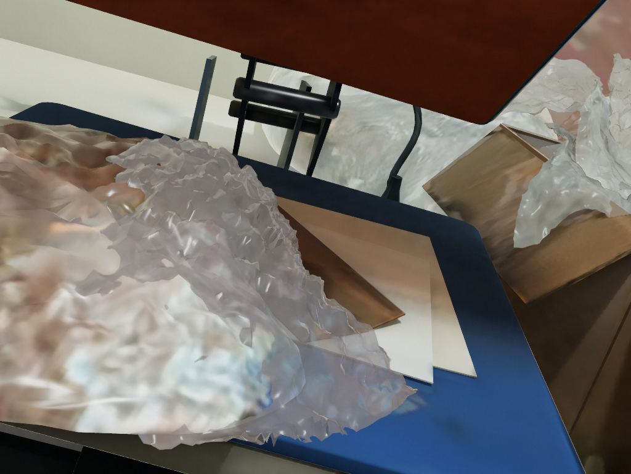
**Question:** Give me the range from the camera to the spot at pixel (246, 361).
**Answer:** Looks like 332mm.

**Question:** Does the gap between the lens and the crumpled plastic packaging near (104, 333) exceed 800mm? Yes or no?
**Answer:** No

**Question:** What's the depth of the spot at pixel (180, 300) in this frame?
**Answer:** It's about 348mm away.

